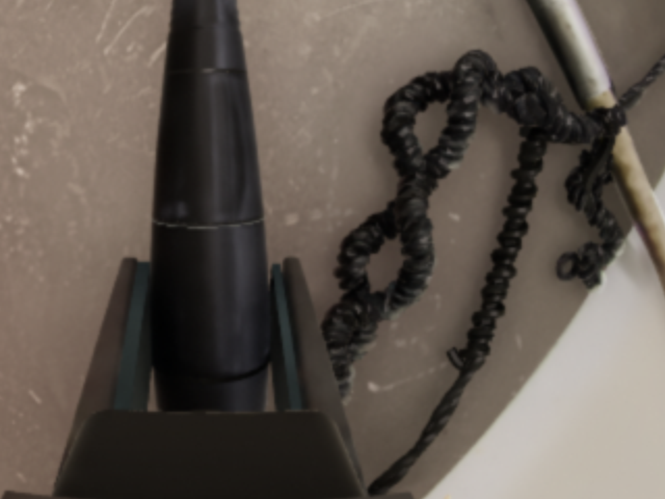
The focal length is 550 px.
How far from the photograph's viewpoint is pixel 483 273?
7.96 inches

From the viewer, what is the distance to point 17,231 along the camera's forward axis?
16.4cm

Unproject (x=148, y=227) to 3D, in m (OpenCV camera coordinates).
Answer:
(-0.060, -0.007, 0.173)

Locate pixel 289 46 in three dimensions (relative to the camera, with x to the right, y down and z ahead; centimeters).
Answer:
(-1.3, -6.5, 17.0)

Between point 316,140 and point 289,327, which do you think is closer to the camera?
point 289,327

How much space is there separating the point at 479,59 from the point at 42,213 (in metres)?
0.15

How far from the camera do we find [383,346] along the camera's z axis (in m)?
0.20

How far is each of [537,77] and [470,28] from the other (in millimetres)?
32

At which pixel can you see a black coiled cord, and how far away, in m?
(526, 175), 0.179 m

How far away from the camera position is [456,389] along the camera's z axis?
7.39 inches

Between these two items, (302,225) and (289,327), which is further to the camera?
(302,225)

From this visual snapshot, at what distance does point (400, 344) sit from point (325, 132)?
0.08 meters

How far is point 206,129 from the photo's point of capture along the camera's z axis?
107 mm

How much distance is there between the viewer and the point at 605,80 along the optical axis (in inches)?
6.98

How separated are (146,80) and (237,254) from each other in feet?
0.27

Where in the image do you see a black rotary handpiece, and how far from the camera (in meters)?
[217,173], 0.109 meters

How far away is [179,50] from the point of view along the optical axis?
106mm

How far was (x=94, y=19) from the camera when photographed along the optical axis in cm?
15.4
